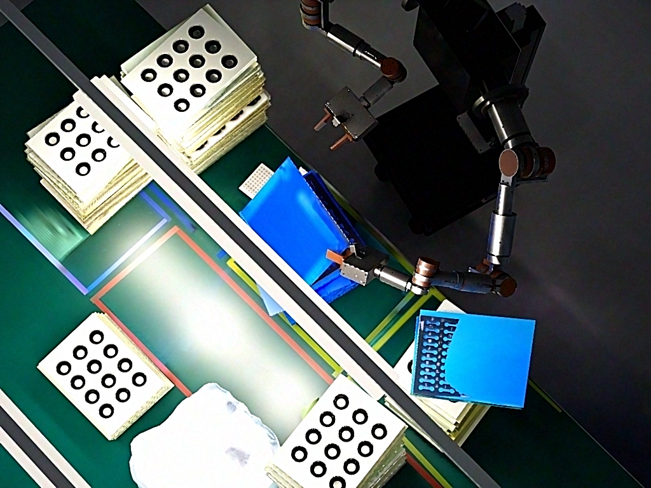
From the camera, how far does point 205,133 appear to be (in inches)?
168.27

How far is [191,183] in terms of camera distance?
372.8cm

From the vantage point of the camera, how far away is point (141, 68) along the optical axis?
4085 mm

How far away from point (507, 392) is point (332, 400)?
0.514 meters

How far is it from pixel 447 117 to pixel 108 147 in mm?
1453

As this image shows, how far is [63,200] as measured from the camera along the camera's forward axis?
4.500 m

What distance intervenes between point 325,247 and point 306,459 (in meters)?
0.629

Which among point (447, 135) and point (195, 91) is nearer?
point (195, 91)

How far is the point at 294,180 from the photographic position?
4.118m

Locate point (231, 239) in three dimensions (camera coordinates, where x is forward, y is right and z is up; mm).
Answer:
(3687, -251, 11)

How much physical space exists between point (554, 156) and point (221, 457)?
133.8cm

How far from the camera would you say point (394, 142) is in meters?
5.079

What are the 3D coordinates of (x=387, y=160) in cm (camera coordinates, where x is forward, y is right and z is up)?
(505.6, 22.8, 30.7)

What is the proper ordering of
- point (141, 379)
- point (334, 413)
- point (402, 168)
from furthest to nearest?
point (402, 168), point (141, 379), point (334, 413)

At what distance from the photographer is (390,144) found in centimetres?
507.6

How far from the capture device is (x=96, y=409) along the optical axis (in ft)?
13.956

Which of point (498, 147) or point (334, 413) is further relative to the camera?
point (498, 147)

